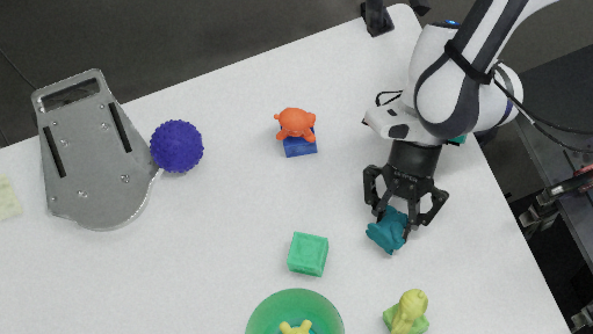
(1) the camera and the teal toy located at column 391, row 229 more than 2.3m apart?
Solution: No
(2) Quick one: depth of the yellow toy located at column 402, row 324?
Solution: About 1.33m.
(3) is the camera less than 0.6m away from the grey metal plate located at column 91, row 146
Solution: No
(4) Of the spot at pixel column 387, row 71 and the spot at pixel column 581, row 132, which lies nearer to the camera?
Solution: The closer one is the spot at pixel column 581, row 132.
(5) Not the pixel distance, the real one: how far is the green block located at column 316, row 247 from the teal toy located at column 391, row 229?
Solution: About 0.12m, straight-line.
